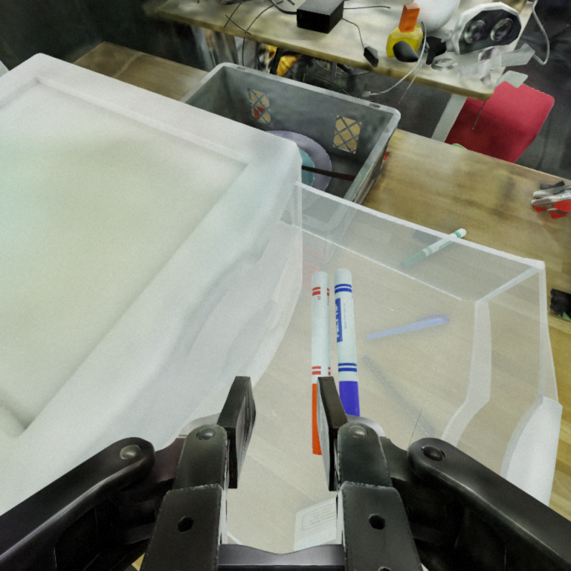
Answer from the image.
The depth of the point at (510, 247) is 49.6 cm.
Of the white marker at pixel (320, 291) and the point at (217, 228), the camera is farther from the white marker at pixel (320, 291).
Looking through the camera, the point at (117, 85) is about 24.9 cm away.
